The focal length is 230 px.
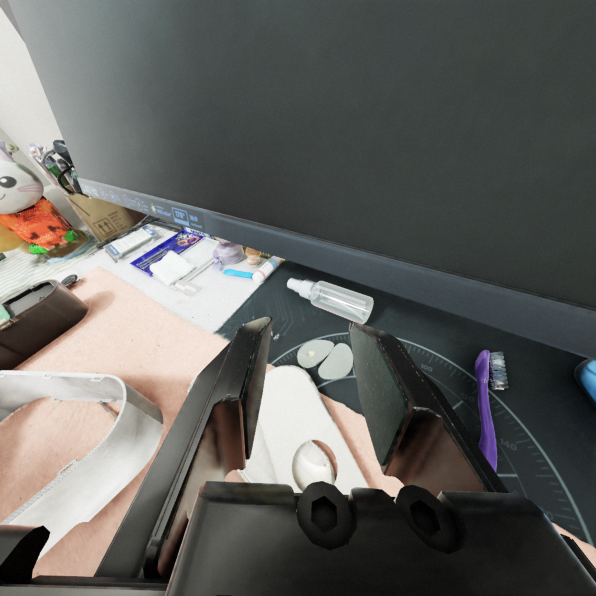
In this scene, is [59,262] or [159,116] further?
[59,262]

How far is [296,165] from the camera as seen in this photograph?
130 mm

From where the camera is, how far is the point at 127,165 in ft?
0.748

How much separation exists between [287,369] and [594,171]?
22.2 cm

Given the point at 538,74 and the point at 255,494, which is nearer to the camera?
the point at 255,494

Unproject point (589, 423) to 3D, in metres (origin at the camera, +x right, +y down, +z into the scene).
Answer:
(0.227, 0.098, 0.178)

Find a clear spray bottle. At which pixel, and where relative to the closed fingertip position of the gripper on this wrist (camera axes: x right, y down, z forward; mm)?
(336,304), offset (38, -5, 157)

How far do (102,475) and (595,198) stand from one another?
30.5cm

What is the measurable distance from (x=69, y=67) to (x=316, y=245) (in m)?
0.301

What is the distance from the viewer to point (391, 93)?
94 mm

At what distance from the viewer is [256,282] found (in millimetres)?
348

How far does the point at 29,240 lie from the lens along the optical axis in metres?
0.430

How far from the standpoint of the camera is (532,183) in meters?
0.083

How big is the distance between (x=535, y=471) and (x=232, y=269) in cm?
38.4

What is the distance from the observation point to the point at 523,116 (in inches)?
3.06

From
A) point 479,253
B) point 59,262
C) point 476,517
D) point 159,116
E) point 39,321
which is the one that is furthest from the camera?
point 59,262

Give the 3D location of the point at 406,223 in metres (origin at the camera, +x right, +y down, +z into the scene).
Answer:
(0.053, -0.036, 0.111)

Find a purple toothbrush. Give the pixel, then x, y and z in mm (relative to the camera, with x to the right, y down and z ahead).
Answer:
(488, 449), at (139, 110, 166)

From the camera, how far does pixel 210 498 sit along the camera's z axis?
22 mm
